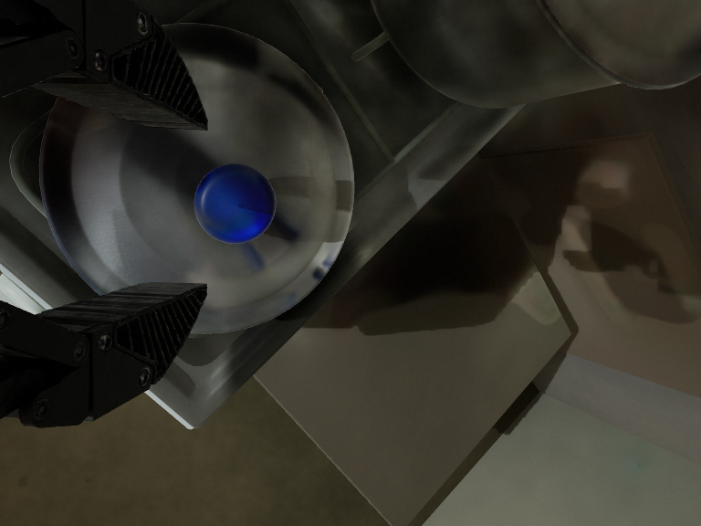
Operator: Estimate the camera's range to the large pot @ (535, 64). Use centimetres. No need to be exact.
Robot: 26 cm from the camera.
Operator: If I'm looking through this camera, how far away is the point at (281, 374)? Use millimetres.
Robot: Roughly 706 mm.
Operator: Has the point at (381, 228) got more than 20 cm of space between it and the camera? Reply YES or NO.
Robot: YES.
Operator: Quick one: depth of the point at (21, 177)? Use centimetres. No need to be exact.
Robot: Its depth is about 26 cm.
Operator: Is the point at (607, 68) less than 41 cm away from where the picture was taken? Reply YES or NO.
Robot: YES.
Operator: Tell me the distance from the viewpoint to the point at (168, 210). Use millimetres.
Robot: Estimated at 250 mm.
